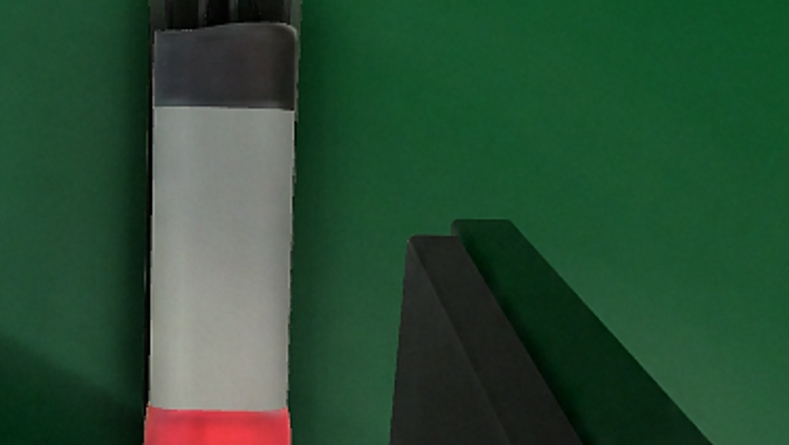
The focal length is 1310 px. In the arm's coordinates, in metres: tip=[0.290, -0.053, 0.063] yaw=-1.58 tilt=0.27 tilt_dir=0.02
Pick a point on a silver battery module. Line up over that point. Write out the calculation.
Silver battery module: pixel (197, 44)
Going straight down, the gripper lands at: (173, 271)
Offset right in the image ≈ 0.003 m
Offset up in the image ≈ 0.027 m
Image right, in the arm's axes = (cos(yaw), sin(yaw)) = (cos(-1.58), sin(-1.58)) = (-0.009, -1.000)
Image up, in the arm's axes = (-sin(yaw), cos(yaw)) = (1.000, -0.009)
Move = offset right × image right + offset up × image up = 0.003 × (-0.009, -1.000) + 0.027 × (1.000, -0.009) = (0.027, -0.003) m
Target = tip + move = (0.290, -0.053) + (0.027, -0.003) = (0.317, -0.056) m
Distance to move = √(0.027² + (-0.003)²) = 0.027 m
Lined up before moving (within 0.02 m)? 0.027 ≥ 0.02, so no
